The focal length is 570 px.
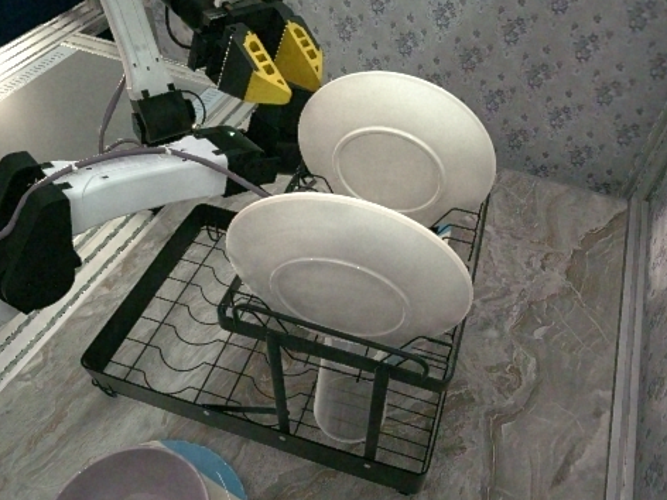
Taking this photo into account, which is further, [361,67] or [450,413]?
[361,67]

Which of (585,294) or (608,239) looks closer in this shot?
(585,294)

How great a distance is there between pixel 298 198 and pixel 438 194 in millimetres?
203

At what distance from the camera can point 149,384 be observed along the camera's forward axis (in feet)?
2.25

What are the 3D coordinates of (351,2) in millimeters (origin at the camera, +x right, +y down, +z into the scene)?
(31, -429, 982)

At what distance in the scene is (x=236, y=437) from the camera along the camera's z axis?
2.196ft

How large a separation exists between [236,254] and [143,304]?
0.35m

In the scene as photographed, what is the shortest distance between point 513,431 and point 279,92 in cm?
47.7

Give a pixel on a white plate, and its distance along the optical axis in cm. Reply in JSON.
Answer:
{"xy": [418, 122], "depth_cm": 49.2}

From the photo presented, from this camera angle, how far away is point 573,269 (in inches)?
33.64

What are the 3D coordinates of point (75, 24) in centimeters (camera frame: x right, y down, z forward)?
(-58.6, -51.4, 132.9)

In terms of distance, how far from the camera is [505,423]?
26.92 inches

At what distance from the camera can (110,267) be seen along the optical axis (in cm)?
84.4

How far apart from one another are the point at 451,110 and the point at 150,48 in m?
0.53

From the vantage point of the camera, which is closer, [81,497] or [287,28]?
[287,28]

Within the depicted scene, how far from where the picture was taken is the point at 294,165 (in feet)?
2.41

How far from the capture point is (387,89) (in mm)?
487

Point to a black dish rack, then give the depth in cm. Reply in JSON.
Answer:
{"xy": [414, 480], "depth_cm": 58.1}

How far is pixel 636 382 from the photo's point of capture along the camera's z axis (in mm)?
733
